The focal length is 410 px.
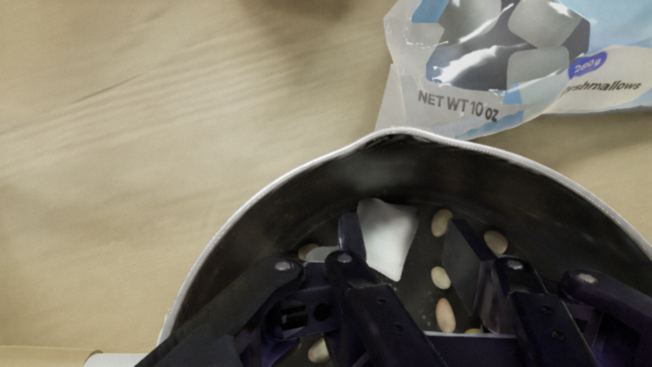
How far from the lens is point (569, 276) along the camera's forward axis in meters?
0.117

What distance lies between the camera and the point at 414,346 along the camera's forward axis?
0.079 meters

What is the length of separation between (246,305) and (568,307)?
0.289 feet

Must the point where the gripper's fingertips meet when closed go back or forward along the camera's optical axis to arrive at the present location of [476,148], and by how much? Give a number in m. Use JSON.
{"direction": "back", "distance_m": 0.036}

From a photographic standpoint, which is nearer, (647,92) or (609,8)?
(609,8)

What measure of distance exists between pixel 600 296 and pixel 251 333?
91mm

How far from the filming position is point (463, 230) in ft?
0.496

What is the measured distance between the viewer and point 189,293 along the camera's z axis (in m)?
0.137

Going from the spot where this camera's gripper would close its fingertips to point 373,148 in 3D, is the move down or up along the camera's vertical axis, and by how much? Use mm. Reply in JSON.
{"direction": "up", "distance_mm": 34}

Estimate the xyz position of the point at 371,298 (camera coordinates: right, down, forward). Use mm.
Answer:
(10, 26, 94)

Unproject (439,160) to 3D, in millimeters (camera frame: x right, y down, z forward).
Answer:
(42, -9, 150)

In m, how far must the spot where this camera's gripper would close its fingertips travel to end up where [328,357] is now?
0.069

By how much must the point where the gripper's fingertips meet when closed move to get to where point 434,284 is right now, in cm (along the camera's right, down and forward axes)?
(2.2, 2.7, 2.8)

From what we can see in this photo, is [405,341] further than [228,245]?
No

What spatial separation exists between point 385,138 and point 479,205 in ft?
0.251

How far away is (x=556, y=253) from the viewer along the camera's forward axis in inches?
6.80

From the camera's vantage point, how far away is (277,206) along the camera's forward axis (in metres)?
0.157

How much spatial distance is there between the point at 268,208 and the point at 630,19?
0.507 ft

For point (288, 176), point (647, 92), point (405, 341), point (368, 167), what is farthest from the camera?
point (647, 92)

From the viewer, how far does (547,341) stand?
8.3 cm

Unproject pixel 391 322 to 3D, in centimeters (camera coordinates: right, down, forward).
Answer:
(1.4, 2.9, 8.6)

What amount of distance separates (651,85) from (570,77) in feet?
0.162

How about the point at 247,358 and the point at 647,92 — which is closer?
the point at 247,358

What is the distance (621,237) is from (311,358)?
0.438 feet

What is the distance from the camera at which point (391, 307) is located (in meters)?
0.091

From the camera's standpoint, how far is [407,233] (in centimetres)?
17.5

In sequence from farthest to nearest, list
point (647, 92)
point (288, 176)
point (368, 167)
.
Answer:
point (647, 92) > point (368, 167) > point (288, 176)
